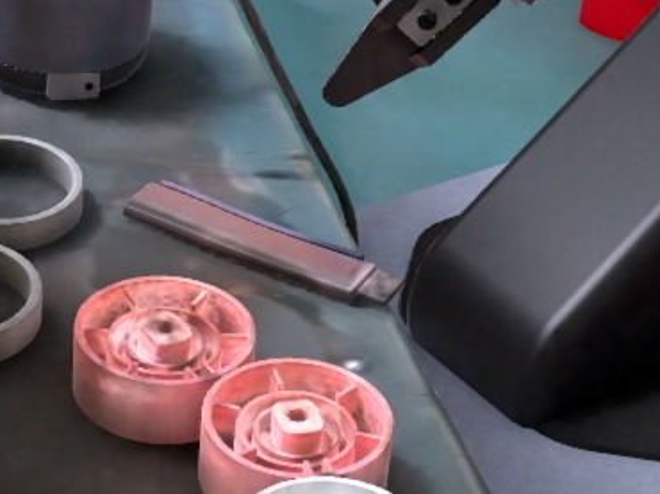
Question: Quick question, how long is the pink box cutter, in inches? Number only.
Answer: 3.9

